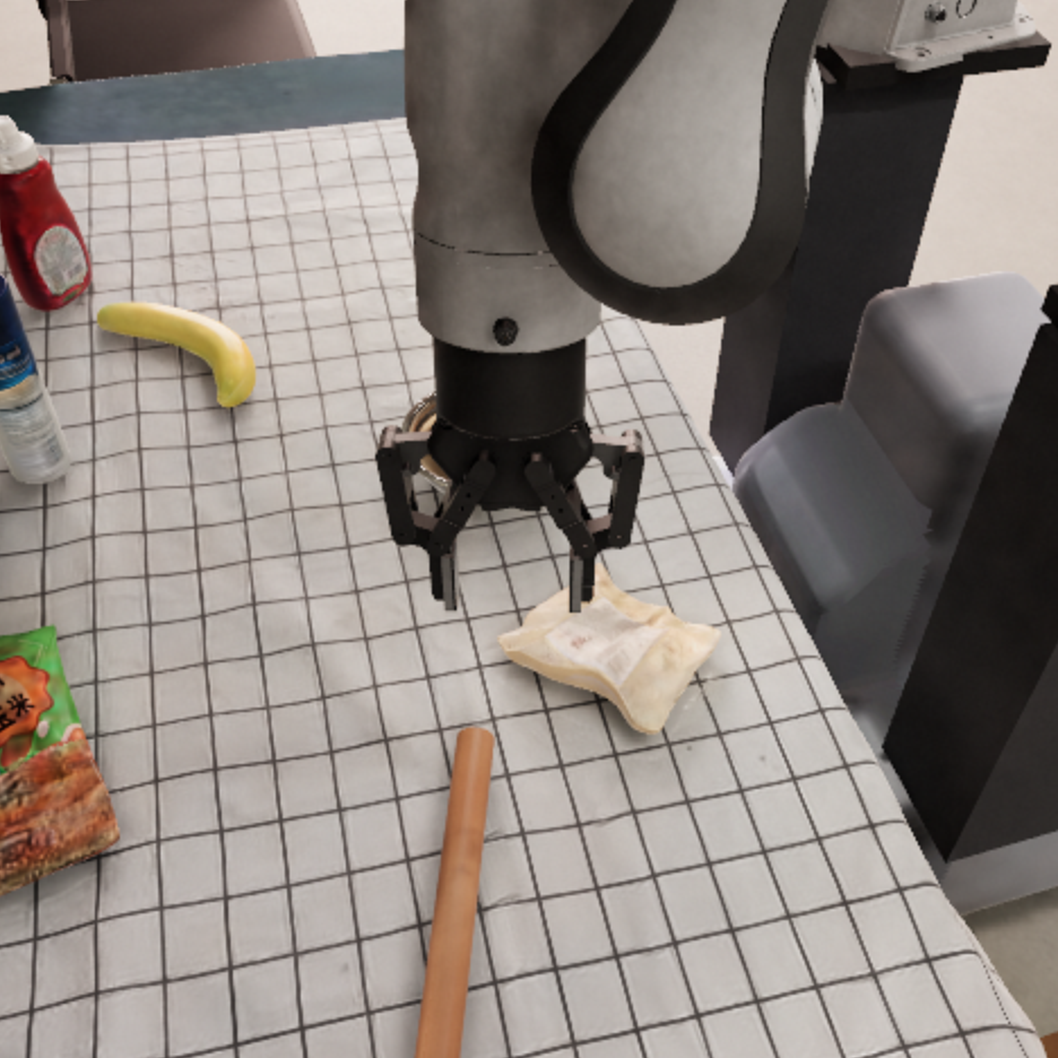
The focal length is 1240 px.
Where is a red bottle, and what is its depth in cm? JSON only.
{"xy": [44, 243], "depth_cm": 109.2}
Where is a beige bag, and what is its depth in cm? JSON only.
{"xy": [638, 643], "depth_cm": 88.3}
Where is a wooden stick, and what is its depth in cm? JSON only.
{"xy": [448, 905], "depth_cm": 74.8}
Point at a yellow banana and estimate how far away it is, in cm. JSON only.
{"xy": [127, 319], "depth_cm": 110.3}
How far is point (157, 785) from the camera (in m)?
0.817
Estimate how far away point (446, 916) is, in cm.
74.3
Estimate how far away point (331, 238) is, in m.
1.242
